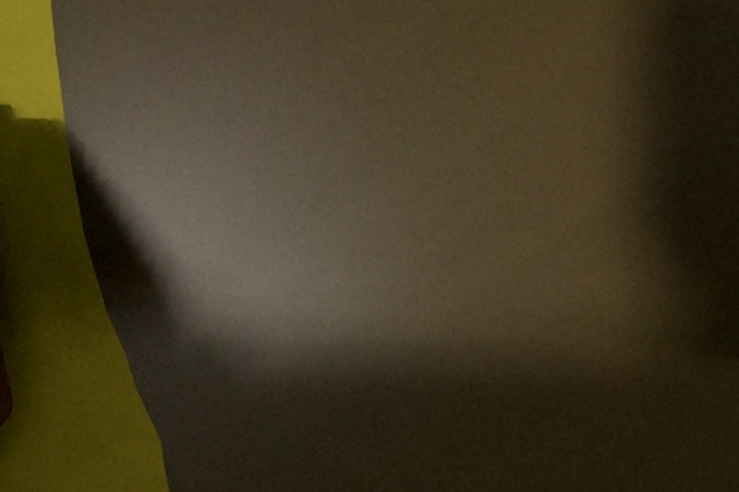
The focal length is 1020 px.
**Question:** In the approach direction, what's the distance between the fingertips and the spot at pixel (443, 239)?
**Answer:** 0.8 cm

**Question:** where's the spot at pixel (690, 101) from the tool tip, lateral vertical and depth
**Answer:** right: 1.6 cm, up: 0.9 cm and forward: 1.4 cm

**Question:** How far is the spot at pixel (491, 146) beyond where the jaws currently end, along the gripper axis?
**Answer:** 1.1 cm

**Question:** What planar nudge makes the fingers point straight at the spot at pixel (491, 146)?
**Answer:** right: 0.1 cm and up: 0.6 cm

